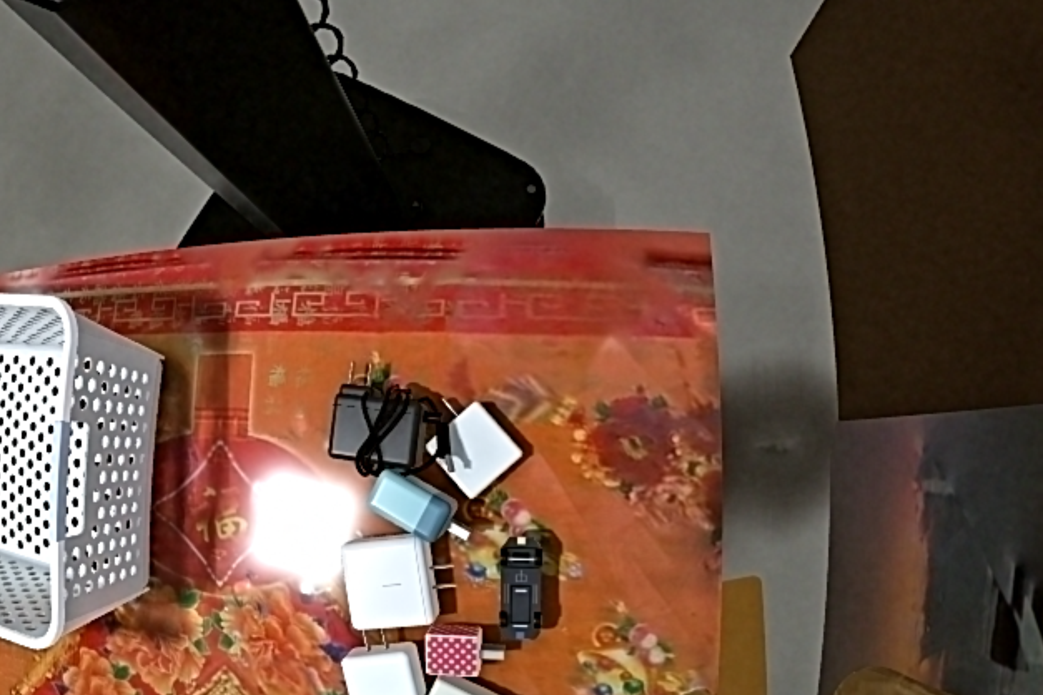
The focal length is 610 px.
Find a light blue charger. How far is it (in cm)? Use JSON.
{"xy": [390, 492], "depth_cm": 35.5}
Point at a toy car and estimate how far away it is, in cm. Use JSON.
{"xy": [513, 564], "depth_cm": 36.9}
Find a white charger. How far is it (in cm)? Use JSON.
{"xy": [400, 689], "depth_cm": 35.3}
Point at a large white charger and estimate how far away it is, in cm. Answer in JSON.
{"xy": [371, 566], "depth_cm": 36.3}
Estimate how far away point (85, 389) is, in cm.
30.0
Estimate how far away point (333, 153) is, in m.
0.559
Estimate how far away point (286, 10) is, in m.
0.369
